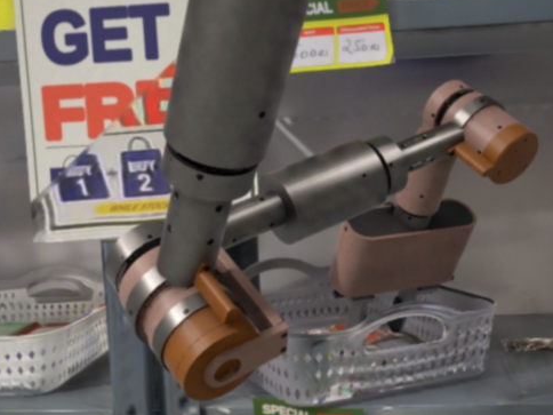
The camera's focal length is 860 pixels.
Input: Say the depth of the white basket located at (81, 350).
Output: Approx. 989mm
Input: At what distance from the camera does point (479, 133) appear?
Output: Approx. 736mm
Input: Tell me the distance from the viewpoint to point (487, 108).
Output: Approx. 747mm
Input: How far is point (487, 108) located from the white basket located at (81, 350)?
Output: Approx. 538mm
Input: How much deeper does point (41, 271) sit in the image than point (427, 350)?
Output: Approx. 377mm
